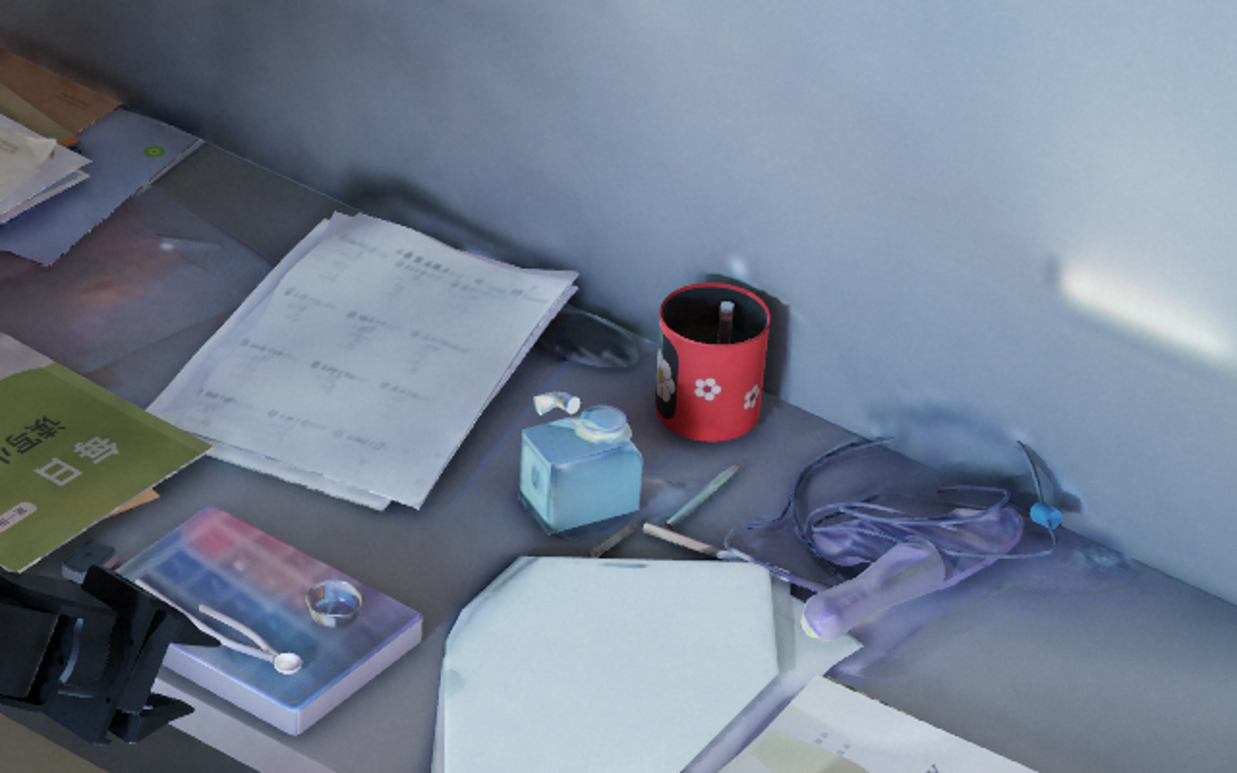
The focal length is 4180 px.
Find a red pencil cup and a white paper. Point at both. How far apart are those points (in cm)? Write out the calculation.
Red pencil cup: at (714, 375), depth ≈ 314.0 cm
White paper: at (619, 652), depth ≈ 294.8 cm
Gap across the image ≈ 20.8 cm
Depth gap = 314.0 - 294.8 = 19.2 cm
Distance = √(gap across the image² + depth gap²) = √(20.8² + 19.2²) = 28.3 cm
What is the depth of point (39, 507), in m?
3.04
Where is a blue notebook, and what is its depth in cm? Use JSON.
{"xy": [76, 207], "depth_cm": 339.1}
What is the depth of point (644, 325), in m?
3.28
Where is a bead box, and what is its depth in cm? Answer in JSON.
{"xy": [225, 567], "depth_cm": 298.5}
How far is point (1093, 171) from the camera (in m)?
2.95
